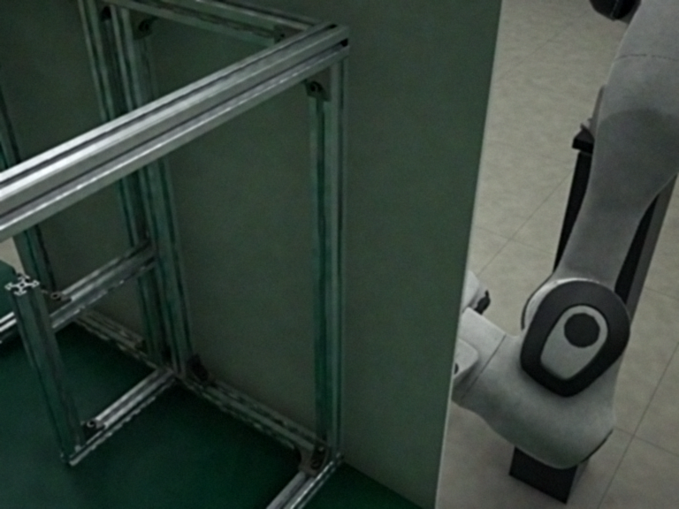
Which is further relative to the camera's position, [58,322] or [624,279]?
[624,279]

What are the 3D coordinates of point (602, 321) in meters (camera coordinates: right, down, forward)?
(0.241, 0.061, 0.694)

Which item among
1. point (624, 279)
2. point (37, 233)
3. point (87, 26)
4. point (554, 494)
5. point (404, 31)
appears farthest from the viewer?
point (554, 494)

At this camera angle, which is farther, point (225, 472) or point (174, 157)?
point (225, 472)

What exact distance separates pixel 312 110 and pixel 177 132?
0.14 metres

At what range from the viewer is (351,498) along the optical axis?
72.3 cm

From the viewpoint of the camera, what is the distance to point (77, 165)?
0.34 m

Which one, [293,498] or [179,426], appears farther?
[179,426]

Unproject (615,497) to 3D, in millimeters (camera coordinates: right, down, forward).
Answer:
(624, 550, 1711)

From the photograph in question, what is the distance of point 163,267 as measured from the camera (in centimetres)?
73.8

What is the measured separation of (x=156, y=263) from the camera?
0.73 metres

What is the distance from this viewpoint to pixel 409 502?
721mm

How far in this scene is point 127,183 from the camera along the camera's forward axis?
69.5 centimetres

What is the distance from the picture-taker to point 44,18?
2.257 ft

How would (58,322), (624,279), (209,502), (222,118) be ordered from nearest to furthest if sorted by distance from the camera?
1. (222,118)
2. (58,322)
3. (209,502)
4. (624,279)

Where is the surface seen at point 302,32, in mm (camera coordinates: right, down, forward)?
(-23, -141, 481)

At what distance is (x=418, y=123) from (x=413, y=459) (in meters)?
0.33

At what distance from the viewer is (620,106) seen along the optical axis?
2.337 ft

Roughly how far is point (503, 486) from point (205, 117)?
4.995 ft

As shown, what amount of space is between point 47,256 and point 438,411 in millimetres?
516

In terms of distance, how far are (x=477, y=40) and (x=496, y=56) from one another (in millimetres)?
15

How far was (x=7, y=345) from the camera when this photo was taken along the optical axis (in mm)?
889

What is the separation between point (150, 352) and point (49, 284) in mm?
176
